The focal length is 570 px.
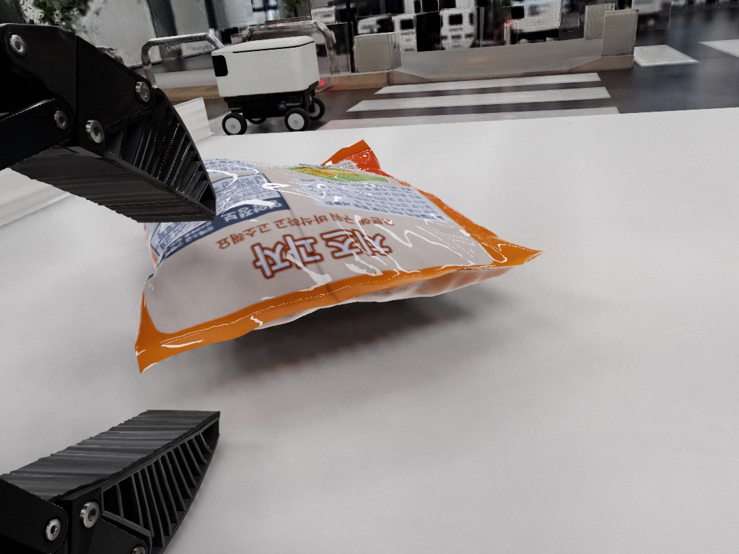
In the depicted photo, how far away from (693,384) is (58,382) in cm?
24.5

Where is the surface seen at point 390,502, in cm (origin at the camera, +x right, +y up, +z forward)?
(0.6, -6.5, 16.5)

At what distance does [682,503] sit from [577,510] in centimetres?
2.8

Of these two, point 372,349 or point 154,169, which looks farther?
point 372,349

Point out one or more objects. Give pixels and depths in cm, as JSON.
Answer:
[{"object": "orange snack bag", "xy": [258, 268], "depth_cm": 20.6}]

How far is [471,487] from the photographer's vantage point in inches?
6.57

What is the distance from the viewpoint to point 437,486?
0.17 meters

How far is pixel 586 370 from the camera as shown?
0.687ft

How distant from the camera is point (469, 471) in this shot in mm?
173

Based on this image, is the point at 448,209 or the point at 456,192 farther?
the point at 456,192

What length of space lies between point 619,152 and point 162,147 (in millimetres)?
403

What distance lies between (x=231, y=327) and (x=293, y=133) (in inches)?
20.26

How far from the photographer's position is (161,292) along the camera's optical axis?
20.2cm

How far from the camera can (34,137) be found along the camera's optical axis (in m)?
0.11

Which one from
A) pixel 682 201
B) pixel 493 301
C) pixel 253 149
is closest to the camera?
pixel 493 301

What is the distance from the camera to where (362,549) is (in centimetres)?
15.3

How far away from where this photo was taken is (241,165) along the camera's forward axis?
0.26 meters

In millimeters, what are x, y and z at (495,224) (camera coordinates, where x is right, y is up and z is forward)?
(77, 32, 346)
